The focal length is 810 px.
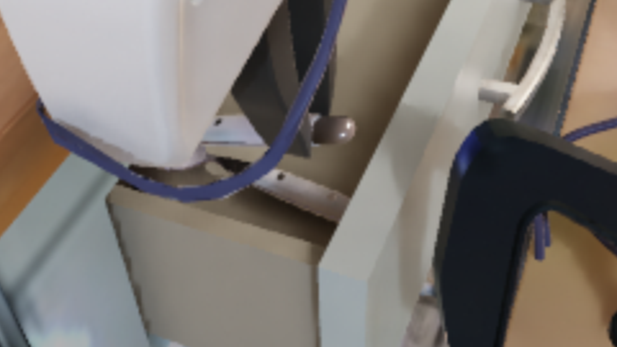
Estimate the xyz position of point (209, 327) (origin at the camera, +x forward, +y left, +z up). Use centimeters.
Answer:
(37.3, 4.6, -7.2)

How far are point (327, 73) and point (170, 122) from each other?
142mm

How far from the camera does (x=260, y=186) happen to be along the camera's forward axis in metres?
0.449

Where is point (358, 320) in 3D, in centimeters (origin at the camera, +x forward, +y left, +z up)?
(29.9, -1.8, -5.4)

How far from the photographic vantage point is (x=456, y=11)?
0.390m

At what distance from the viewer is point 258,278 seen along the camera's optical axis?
0.328m

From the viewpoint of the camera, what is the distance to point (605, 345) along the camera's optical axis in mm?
327

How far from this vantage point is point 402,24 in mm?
568

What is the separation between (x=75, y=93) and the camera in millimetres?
195

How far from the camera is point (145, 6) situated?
0.168 metres

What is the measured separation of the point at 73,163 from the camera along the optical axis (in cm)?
28.3

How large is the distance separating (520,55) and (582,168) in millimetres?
1500

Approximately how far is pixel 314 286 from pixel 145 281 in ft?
0.305

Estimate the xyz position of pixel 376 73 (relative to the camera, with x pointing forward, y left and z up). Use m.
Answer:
(0.532, -0.043, 0.065)

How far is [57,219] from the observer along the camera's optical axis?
0.926 feet
